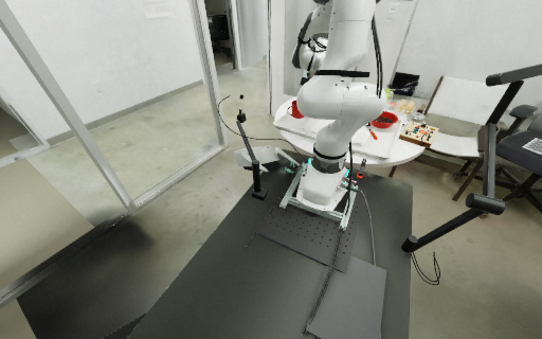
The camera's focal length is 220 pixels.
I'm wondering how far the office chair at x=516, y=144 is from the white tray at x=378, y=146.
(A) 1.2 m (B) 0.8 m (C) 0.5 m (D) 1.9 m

(A)

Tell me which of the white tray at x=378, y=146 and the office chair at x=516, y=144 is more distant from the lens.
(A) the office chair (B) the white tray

(A)

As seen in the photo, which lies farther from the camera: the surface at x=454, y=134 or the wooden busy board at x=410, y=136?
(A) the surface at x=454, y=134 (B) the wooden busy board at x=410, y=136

(A)

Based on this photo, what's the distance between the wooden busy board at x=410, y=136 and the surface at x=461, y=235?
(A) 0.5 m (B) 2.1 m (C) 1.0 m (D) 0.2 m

(C)

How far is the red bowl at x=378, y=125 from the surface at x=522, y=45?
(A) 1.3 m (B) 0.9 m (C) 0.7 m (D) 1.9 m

(A)

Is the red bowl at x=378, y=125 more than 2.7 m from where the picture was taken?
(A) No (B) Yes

(A)

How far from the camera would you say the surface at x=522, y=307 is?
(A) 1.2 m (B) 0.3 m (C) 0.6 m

(A)

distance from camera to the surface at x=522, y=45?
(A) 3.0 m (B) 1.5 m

(B)

